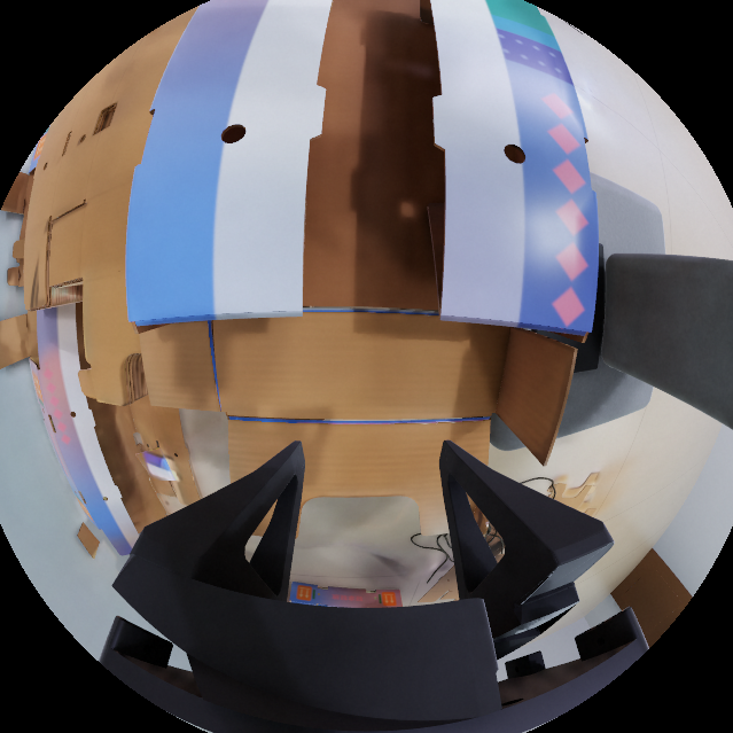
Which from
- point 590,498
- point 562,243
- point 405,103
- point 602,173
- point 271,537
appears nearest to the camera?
point 271,537

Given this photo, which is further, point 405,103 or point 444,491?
point 405,103

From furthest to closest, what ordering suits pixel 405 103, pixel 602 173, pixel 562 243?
1. pixel 602 173
2. pixel 405 103
3. pixel 562 243

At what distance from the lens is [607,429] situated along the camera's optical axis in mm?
623

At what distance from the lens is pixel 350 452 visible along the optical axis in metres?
0.223

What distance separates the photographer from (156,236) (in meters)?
0.092

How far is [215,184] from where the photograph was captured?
0.300 feet

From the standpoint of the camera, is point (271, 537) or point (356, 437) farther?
point (356, 437)

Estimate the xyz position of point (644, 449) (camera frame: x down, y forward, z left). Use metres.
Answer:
(0.345, 0.690, -1.163)

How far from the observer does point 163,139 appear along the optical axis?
75 mm

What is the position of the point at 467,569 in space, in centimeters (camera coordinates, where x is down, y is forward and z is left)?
(7.2, 7.4, -3.6)

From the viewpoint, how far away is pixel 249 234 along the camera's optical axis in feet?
0.336

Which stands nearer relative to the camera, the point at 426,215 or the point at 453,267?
the point at 453,267

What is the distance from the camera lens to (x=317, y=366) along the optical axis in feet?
0.666

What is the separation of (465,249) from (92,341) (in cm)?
33.9

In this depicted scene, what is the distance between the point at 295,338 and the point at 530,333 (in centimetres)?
17.2

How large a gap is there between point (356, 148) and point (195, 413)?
590mm

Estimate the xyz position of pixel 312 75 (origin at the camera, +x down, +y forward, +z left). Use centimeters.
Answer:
(-14.6, 8.0, 2.7)

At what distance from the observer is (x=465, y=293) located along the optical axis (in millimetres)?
119

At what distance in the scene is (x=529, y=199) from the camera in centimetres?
10.1

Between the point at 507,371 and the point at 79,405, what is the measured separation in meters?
0.625

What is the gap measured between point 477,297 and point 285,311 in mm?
90

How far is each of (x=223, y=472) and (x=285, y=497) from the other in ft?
2.015
